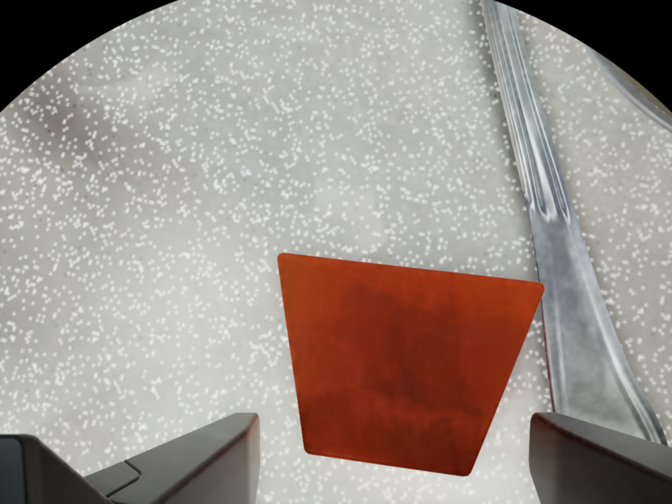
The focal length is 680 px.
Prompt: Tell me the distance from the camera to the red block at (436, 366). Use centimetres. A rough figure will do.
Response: 11

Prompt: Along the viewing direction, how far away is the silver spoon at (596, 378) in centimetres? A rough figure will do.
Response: 14

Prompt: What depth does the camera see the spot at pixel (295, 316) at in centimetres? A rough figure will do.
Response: 11

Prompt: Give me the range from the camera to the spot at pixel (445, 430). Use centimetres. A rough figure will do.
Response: 10

